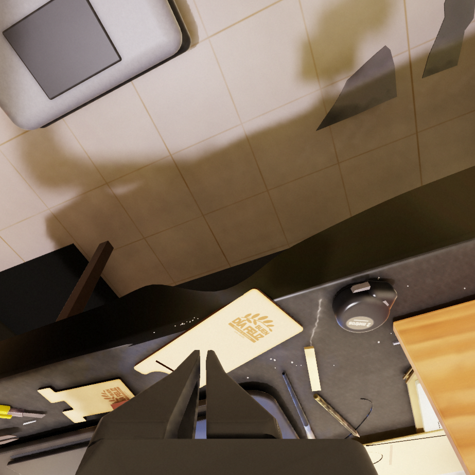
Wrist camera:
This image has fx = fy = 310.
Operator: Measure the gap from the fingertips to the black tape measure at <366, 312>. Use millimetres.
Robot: 196 millimetres
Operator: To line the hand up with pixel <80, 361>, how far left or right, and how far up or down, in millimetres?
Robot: Left: 157 millimetres, down: 136 millimetres
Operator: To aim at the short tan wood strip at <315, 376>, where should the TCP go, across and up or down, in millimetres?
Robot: Right: 122 millimetres, down: 163 millimetres
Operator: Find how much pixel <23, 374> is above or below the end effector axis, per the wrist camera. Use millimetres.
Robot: Down: 161 millimetres
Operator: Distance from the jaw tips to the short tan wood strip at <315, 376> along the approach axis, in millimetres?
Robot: 187 millimetres
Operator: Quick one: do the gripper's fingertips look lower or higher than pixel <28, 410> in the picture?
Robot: Higher
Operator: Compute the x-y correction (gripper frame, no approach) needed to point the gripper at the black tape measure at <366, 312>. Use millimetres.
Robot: Right: 144 millimetres, down: 43 millimetres
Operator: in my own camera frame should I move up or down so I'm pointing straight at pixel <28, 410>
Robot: Down
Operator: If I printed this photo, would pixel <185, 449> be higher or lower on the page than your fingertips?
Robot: Lower
